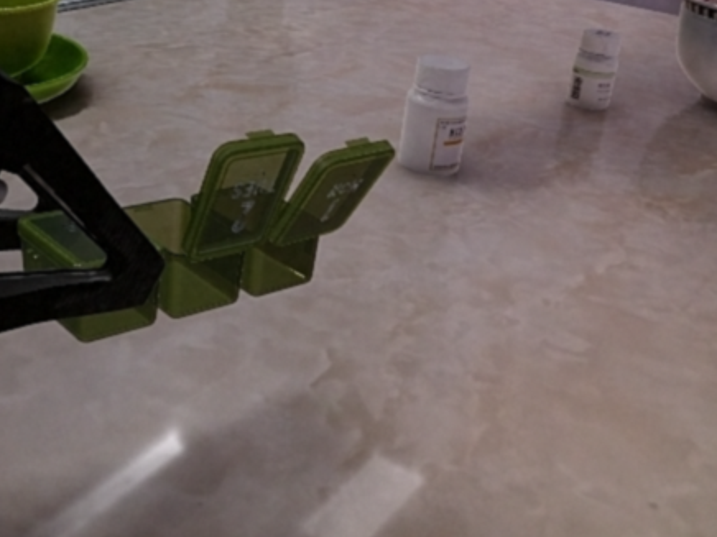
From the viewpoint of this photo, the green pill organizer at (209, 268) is 0.29m away.
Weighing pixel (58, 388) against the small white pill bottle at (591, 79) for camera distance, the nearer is pixel (58, 388).
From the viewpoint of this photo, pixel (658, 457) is 0.33m away.
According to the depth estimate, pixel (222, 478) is 0.30m from the camera.
